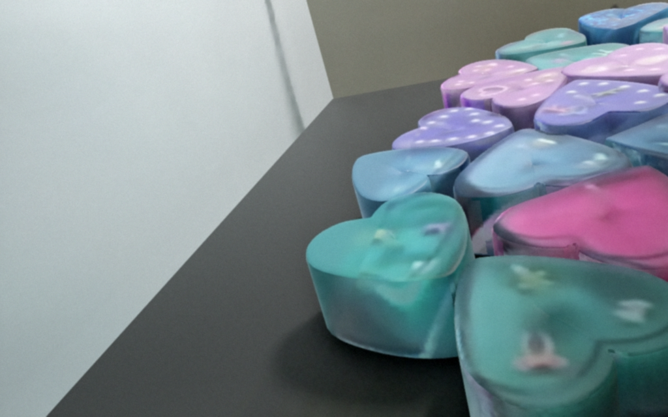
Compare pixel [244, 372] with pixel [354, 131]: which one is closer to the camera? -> pixel [244, 372]
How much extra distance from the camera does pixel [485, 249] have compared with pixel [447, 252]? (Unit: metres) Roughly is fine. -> 0.03 metres
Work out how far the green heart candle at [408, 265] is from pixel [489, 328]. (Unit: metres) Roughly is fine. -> 0.03 metres
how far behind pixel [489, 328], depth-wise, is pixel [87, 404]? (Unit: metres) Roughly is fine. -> 0.05 metres
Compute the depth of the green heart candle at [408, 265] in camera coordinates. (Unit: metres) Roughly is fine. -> 0.12 metres
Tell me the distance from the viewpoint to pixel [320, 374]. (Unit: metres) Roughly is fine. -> 0.13 metres
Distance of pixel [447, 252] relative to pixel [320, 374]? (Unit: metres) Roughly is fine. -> 0.04 metres
